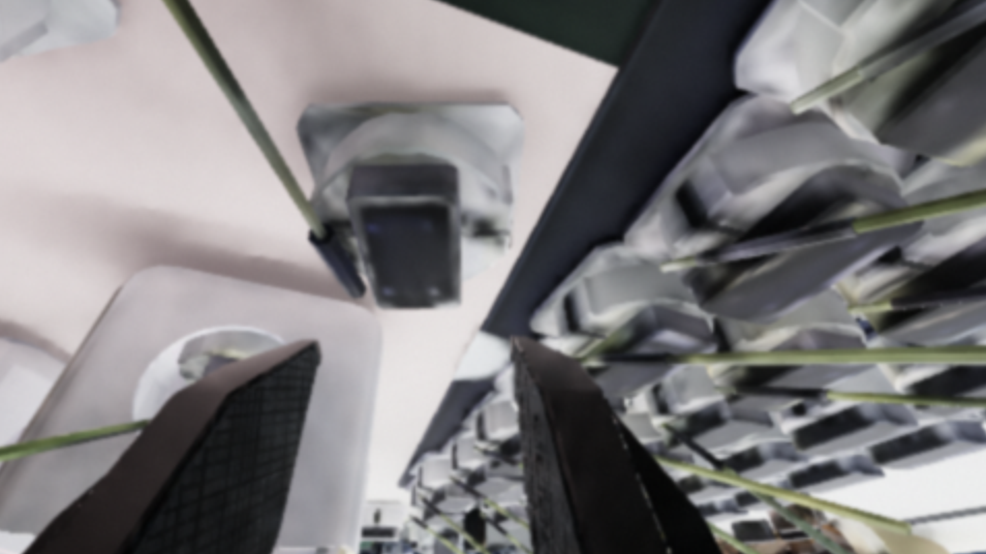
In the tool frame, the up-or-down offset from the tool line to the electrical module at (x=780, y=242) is 2.3 cm up.
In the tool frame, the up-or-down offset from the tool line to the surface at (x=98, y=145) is 3.5 cm up.
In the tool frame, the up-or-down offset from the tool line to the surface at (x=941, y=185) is 2.7 cm up.
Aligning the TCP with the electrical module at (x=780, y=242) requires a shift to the right.
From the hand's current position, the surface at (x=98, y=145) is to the left.
